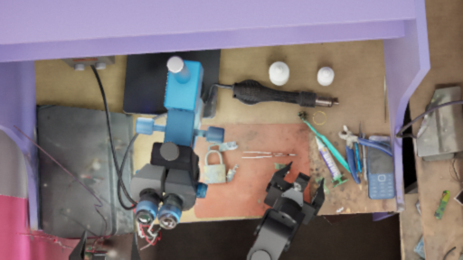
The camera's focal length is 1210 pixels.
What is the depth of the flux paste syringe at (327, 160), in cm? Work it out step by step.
Physical size ≈ 9.0 cm
Edges: (316, 142), (338, 178)
Size in pixels = √((338 − 316)² + (178 − 142)²) = 42 px
Distance from the camera = focal length × physical size ÷ size in pixels = 1210 × 9.0 ÷ 42 = 259.3 cm
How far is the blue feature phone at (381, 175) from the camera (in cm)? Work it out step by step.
Physical size ≈ 10.3 cm
Edges: (381, 150), (381, 199)
Size in pixels = 199 − 150 = 49 px
Distance from the camera = focal length × physical size ÷ size in pixels = 1210 × 10.3 ÷ 49 = 254.3 cm
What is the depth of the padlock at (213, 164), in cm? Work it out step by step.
Physical size ≈ 7.3 cm
Edges: (213, 149), (215, 183)
Size in pixels = √((215 − 213)² + (183 − 149)²) = 34 px
Distance from the camera = focal length × physical size ÷ size in pixels = 1210 × 7.3 ÷ 34 = 259.8 cm
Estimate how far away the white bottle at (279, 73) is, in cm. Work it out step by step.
Physical size ≈ 4.1 cm
Edges: (269, 73), (289, 73)
Size in pixels = 289 − 269 = 20 px
Distance from the camera = focal length × physical size ÷ size in pixels = 1210 × 4.1 ÷ 20 = 248.1 cm
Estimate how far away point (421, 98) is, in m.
2.589
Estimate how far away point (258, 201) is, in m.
2.578
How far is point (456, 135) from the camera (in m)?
2.551
